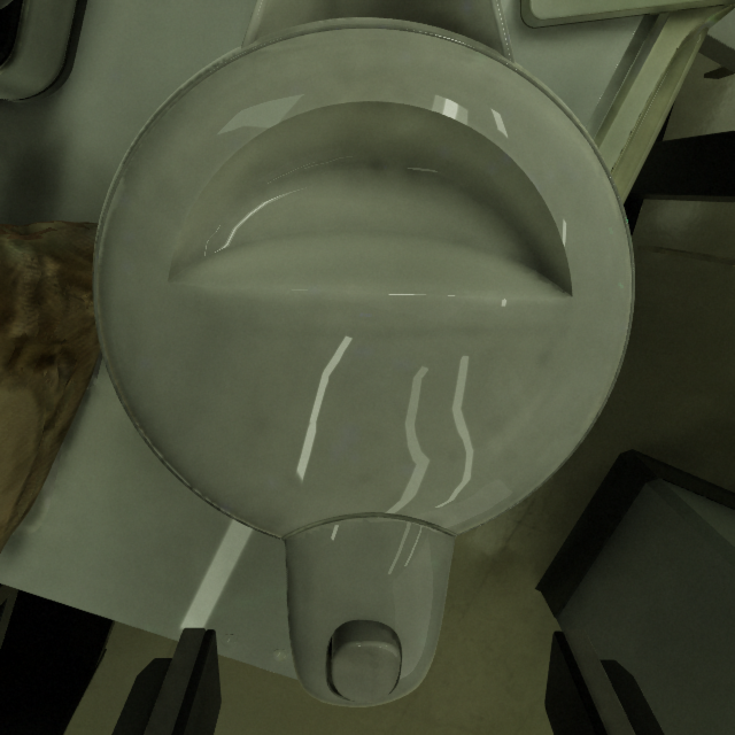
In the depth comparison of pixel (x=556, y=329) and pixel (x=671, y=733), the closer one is pixel (x=556, y=329).
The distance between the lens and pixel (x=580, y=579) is 1.260 metres.
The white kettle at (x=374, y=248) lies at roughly 0.107 metres from the camera.
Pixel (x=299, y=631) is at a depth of 0.135 metres.
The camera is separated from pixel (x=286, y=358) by 0.100 metres.
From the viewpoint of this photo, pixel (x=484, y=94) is 0.099 metres away.
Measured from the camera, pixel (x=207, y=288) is 0.100 metres away.
